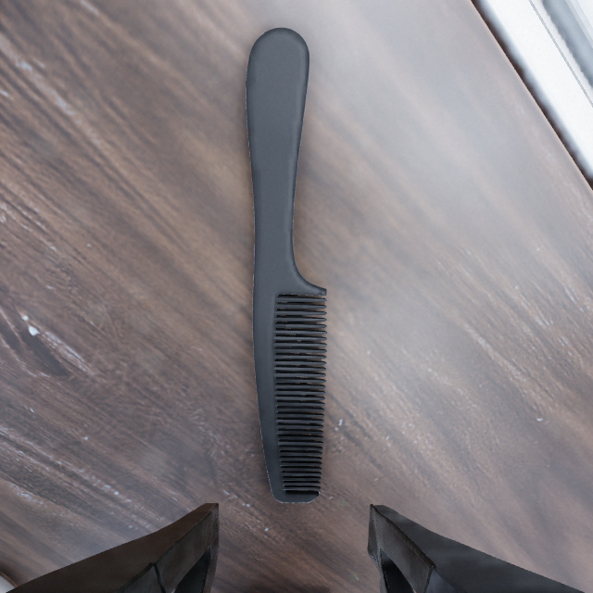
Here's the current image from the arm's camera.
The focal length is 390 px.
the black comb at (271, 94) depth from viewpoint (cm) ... 11.6
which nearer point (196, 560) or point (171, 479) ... point (196, 560)
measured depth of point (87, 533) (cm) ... 19.4
